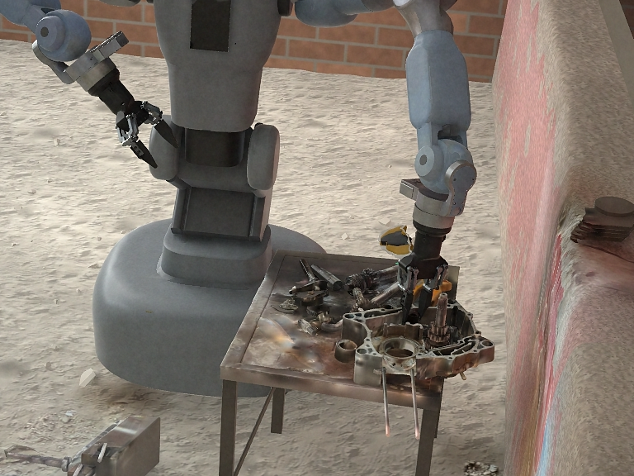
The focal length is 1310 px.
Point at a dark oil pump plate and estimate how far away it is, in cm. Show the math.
Location: (309, 297)
Endpoints: (291, 299), (323, 298)
Apparent size = √((323 - 291)² + (299 - 298)²) = 32 px
Real size ≈ 6.2 cm
Distance = focal length × real size / apparent size = 1310 × 6.2 / 32 = 253.8 cm
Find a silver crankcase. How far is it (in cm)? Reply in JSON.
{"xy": [374, 327], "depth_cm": 239.7}
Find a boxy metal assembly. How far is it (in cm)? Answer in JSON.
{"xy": [112, 455], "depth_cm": 260.9}
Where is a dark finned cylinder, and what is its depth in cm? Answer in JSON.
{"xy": [618, 215], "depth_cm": 228.4}
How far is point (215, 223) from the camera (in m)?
3.028
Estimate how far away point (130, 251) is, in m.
3.128
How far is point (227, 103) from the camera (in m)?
2.716
